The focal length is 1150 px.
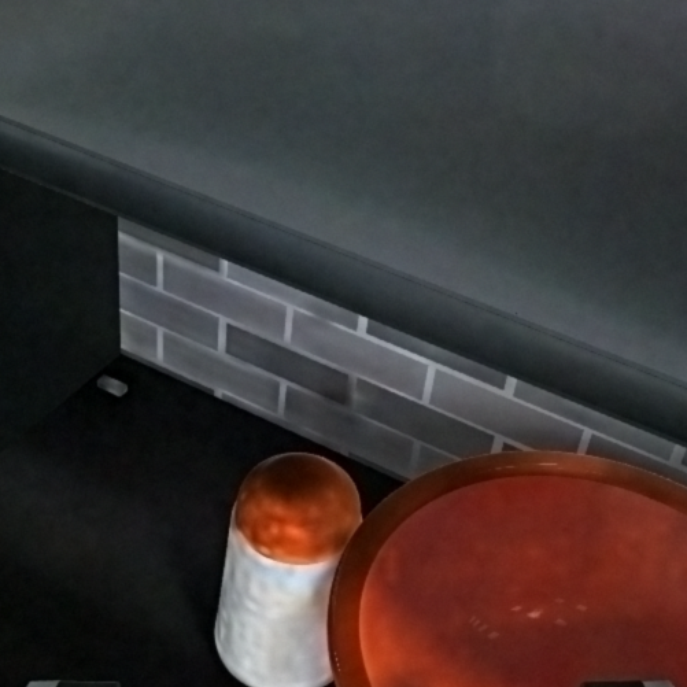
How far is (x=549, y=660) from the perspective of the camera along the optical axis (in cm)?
28.3

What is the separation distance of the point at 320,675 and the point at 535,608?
57 millimetres

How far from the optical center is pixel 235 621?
26.7 centimetres

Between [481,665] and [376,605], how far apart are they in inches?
1.64

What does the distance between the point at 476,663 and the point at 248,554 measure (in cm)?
6.8

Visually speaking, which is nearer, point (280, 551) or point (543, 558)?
point (280, 551)

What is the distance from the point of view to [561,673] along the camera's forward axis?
0.282 meters

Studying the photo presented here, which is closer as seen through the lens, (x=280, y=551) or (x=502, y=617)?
(x=280, y=551)

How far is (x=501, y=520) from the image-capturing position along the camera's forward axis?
0.278m

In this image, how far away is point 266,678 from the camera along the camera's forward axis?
0.887ft

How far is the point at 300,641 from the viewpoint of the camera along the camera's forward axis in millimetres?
263

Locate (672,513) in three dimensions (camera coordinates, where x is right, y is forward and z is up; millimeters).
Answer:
(78, 269, -40)

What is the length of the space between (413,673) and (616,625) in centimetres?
5.3

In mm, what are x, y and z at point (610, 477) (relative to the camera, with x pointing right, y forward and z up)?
(64, 272, -32)

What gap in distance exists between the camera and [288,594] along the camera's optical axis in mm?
253

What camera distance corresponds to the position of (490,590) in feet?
0.928

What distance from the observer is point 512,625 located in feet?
0.934

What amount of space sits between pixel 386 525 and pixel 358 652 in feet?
0.114

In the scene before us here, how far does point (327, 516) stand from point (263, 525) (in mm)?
14

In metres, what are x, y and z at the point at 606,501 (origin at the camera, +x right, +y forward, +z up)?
(0.063, 0.276, -0.038)
